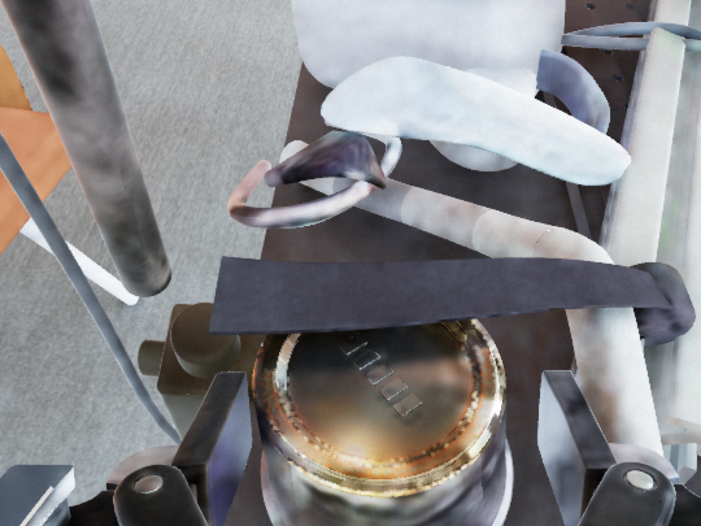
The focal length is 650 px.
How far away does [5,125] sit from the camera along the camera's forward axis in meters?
0.95

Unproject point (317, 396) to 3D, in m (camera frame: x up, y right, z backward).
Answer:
(-0.030, -0.007, -0.151)

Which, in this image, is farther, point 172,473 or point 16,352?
point 16,352

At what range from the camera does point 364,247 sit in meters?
0.28

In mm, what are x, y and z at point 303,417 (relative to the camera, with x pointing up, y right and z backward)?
(-34, -10, -149)

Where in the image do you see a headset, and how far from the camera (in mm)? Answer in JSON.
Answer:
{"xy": [387, 17], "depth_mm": 283}

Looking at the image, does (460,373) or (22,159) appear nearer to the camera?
(460,373)

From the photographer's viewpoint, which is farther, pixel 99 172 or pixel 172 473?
pixel 99 172

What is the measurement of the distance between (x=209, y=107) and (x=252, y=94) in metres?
0.12

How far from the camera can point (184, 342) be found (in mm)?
231

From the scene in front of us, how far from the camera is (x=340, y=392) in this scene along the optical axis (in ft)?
0.50

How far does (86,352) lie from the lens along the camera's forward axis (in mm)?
1238

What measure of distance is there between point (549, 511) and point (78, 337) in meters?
1.20

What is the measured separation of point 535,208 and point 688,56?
0.340 ft

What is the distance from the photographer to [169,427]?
332 mm

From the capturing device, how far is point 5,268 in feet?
4.50

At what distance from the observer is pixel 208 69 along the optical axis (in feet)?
5.86

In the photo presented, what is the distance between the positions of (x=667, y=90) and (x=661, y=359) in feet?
0.41
